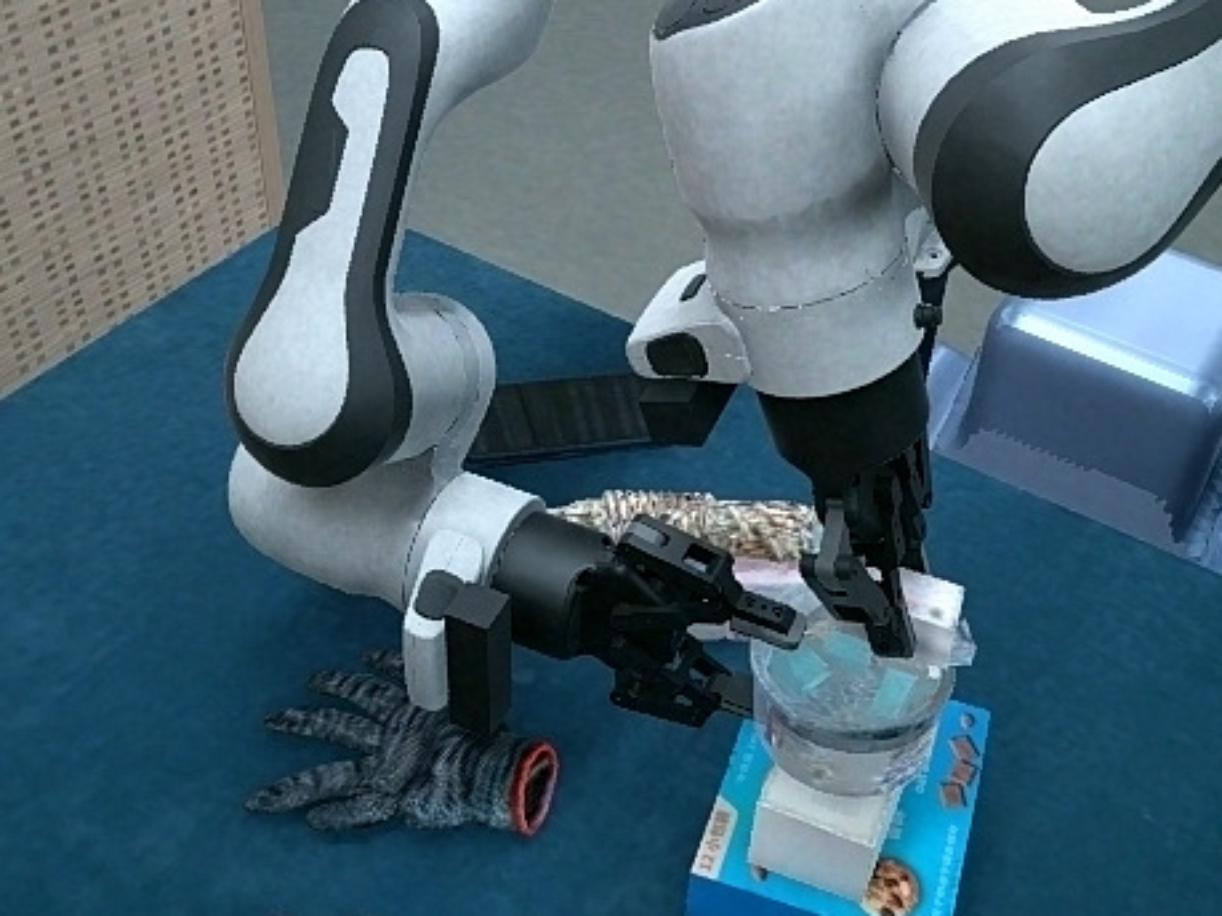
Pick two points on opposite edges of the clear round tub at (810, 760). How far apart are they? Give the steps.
True size ≈ 9.2 cm
Opposite edges: (756, 730), (928, 760)
Size in the image = sqrt((928 - 756)^2 + (760 - 730)^2) = 175 px
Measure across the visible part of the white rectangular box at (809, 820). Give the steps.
True size ≈ 6.8 cm
Opposite edges: (756, 801), (881, 846)
Size in the image = sqrt((881 - 756)^2 + (846 - 801)^2) = 133 px
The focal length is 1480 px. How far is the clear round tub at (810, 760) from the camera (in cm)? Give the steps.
Depth = focal length * true size / size in the image = 1480 * 9.2 / 175 = 77.8 cm
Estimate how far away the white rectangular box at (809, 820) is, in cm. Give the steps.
Depth = focal length * true size / size in the image = 1480 * 6.8 / 133 = 75.7 cm
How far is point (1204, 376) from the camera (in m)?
1.188
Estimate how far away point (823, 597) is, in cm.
67.1
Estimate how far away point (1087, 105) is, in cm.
49.4
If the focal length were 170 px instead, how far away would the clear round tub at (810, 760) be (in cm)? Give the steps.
Depth = focal length * true size / size in the image = 170 * 9.2 / 175 = 8.9 cm
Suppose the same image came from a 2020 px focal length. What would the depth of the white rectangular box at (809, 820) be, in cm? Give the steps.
Depth = focal length * true size / size in the image = 2020 * 6.8 / 133 = 103.3 cm
